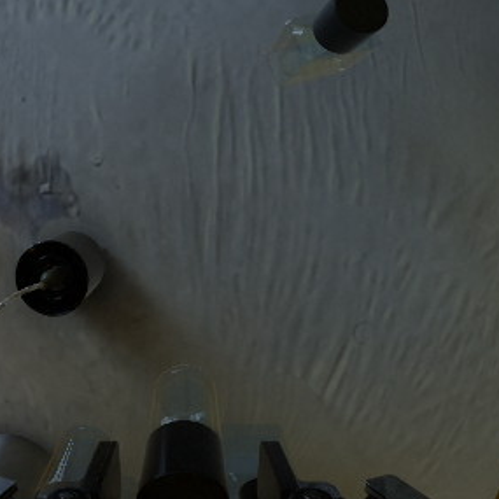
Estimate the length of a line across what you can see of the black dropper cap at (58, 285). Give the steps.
Real size: about 3.2 cm
Edges: (17, 262), (84, 299)
Size in pixels = sqrt((84 - 17)^2 + (299 - 262)^2) = 77 px
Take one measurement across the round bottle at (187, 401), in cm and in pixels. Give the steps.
Real size: about 2.9 cm
Edges: (152, 401), (216, 402)
Size in pixels = sqrt((216 - 152)^2 + (402 - 401)^2) = 64 px
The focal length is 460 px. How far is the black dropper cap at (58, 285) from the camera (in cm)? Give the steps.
Depth = focal length * real size / size in pixels = 460 * 3.2 / 77 = 19.1 cm
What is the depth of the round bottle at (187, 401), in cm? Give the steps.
Depth = focal length * real size / size in pixels = 460 * 2.9 / 64 = 20.8 cm
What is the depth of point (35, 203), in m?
0.209
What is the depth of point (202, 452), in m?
0.153
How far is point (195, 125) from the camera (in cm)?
20.0
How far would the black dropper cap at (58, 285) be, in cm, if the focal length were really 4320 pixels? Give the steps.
Depth = focal length * real size / size in pixels = 4320 * 3.2 / 77 = 179.5 cm
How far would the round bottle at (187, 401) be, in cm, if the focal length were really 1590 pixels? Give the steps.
Depth = focal length * real size / size in pixels = 1590 * 2.9 / 64 = 72.0 cm
